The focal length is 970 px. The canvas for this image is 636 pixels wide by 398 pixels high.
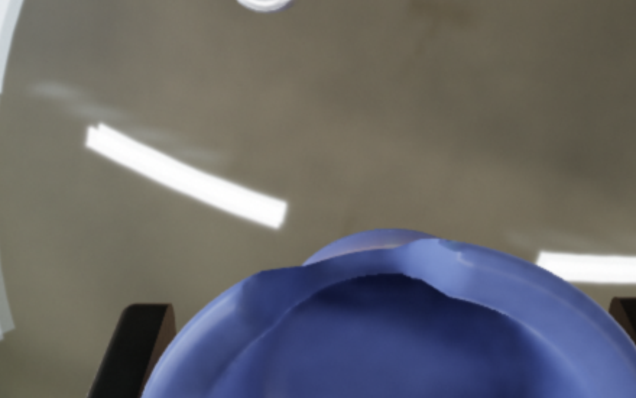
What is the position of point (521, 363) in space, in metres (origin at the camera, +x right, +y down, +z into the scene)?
(0.026, 0.021, 0.123)

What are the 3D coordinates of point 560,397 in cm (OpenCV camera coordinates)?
(2.9, 2.4, 11.6)

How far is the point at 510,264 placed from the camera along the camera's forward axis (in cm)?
9.6

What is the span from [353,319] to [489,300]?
27 millimetres

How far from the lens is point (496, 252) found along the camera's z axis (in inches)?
3.81

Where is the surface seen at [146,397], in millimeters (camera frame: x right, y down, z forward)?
(-18, 21, 104)

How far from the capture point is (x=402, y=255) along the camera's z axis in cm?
10.6

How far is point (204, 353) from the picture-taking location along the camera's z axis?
0.102 meters

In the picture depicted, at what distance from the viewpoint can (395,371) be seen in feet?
0.410

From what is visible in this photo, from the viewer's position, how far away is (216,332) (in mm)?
100

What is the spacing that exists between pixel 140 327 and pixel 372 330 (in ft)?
0.095

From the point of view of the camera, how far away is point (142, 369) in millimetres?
112

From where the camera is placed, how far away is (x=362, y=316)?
121mm

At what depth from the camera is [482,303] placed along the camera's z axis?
100 millimetres
